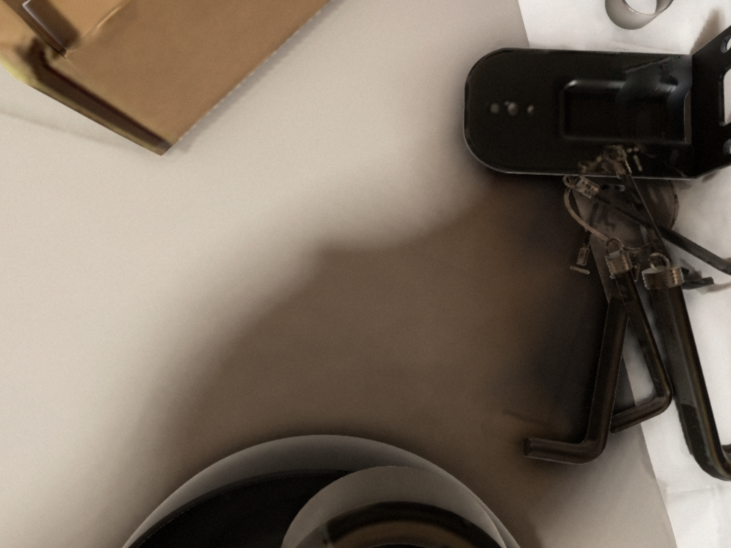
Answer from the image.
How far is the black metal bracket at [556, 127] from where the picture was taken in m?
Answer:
Estimated at 0.151 meters.
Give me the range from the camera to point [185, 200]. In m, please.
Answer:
The depth is 0.155 meters.
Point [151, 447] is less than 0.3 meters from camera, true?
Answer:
Yes
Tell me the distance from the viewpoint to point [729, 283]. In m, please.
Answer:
0.161 meters, roughly.
